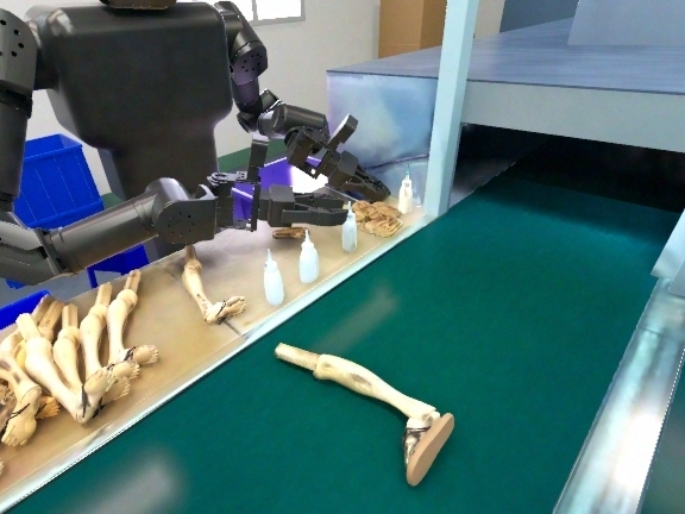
Say the depth of the tan toy leg located at (x=192, y=258). A rough figure will do. Say it as you would aloud.
seventy-one centimetres
depth from camera for point (x=526, y=287)
A rough figure will do. Say it as you would aloud.
sixty-eight centimetres
Let me check the distance from the tan toy leg located at (x=192, y=258) to point (x=526, y=287). A rough figure will do. Say it as you would aloud.
sixty-one centimetres
What distance separates point (x=67, y=158) from point (x=481, y=207)? A rough figure will do. Say it as you would aloud.
two hundred three centimetres
What's the distance to point (x=502, y=478) from the camera position? A rough figure will do. Say it as you would aloud.
forty-one centimetres
Point (x=221, y=22) from point (x=0, y=101), distance? A rough figure will do. Say it as you would aloud.
forty-one centimetres
Camera distance of point (x=67, y=158)? A rough figure will do. Say it as you would aloud.
one hundred eighty-five centimetres
Along the viewing direction, how far away is point (x=221, y=22)? A rough figure will do. Say it as you would aloud.
seventy-three centimetres
